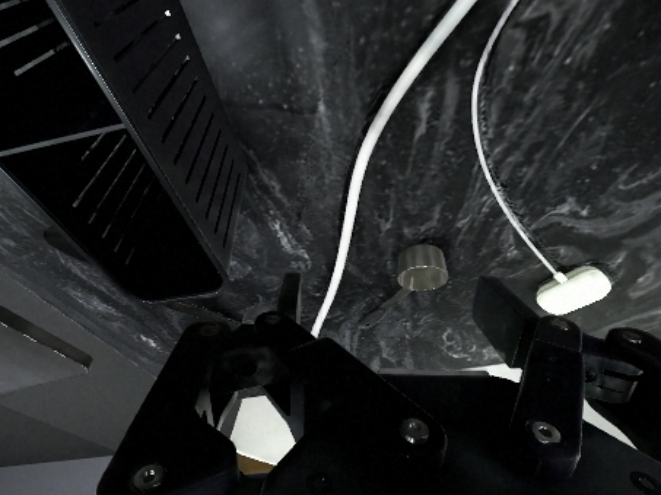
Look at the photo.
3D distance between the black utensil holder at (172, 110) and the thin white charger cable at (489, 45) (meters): 0.174
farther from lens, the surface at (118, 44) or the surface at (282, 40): surface at (282, 40)
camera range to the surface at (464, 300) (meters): 0.374
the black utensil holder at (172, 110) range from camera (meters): 0.155
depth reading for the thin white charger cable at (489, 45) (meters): 0.207
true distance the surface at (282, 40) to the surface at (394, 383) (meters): 0.196
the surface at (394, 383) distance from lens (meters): 0.089
